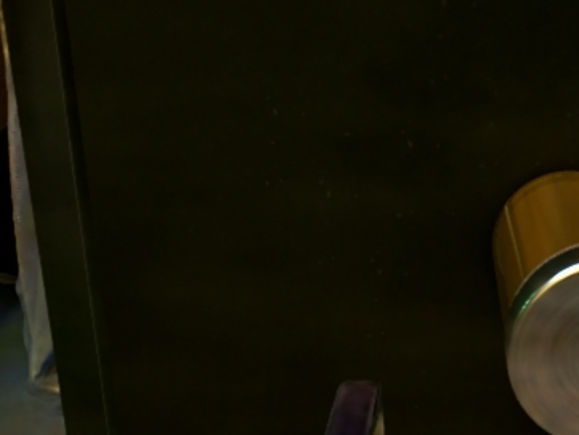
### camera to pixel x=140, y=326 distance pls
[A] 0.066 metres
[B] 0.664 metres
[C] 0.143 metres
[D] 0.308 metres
[D] 0.308 metres

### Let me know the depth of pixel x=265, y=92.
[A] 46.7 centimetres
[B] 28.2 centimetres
[B] 28.2 centimetres

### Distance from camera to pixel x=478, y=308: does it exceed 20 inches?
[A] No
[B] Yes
[A] No

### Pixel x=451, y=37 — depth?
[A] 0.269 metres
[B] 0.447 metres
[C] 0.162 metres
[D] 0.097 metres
[A] 0.269 metres

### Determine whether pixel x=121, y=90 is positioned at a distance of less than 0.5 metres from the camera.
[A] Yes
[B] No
[A] Yes

